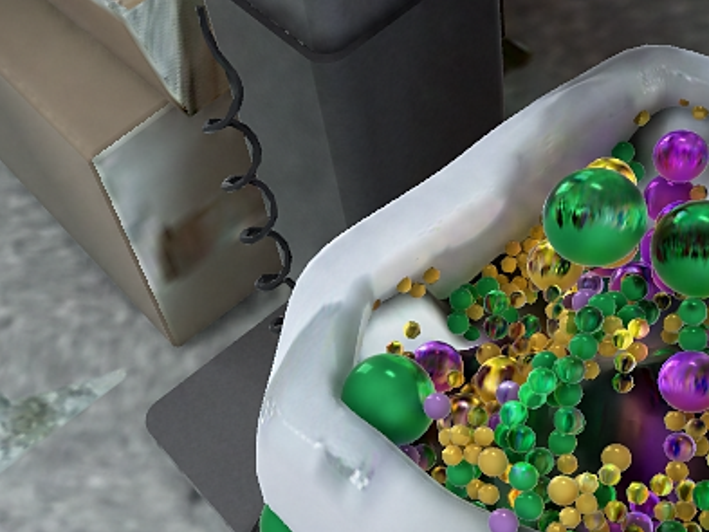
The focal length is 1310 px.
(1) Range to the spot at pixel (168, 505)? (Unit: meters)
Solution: 1.53 metres
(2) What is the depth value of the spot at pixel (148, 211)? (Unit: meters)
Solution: 1.45 metres
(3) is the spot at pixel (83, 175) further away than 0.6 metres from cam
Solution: yep
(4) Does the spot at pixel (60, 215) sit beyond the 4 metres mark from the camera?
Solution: nope
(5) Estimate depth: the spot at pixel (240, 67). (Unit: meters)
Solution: 1.00 metres
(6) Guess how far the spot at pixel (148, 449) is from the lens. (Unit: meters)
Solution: 1.58 metres
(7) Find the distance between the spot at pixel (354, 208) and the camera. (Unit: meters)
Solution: 1.01 metres
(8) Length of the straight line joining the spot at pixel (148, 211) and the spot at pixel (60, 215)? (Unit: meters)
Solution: 0.33 metres
